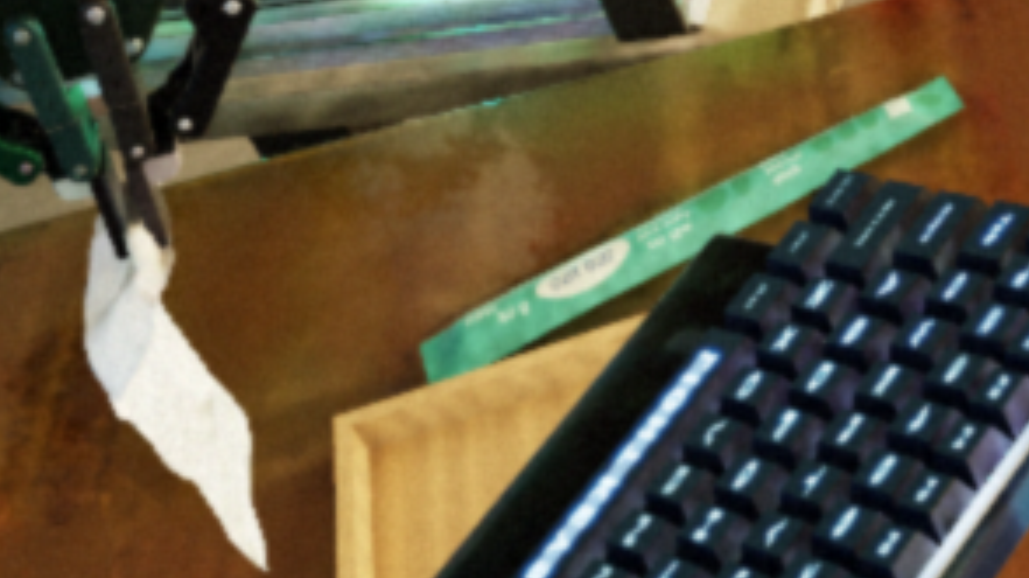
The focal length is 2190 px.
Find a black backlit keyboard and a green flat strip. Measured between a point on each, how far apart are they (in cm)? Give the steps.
Black backlit keyboard: at (845, 380), depth ≈ 55.1 cm
Green flat strip: at (558, 292), depth ≈ 95.0 cm
Offset in the image plane ≈ 3.8 cm
Depth offset = 95.0 − 55.1 = 39.9 cm
Total distance = √(offset in the image plane² + depth offset²) = √(3.8² + 39.9²) = 40.1 cm
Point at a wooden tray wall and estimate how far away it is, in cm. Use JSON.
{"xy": [600, 348], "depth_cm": 89.5}
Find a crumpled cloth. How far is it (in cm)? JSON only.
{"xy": [155, 359], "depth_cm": 79.8}
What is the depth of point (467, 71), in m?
1.17
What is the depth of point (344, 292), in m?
1.03
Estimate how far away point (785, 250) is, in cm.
59.8
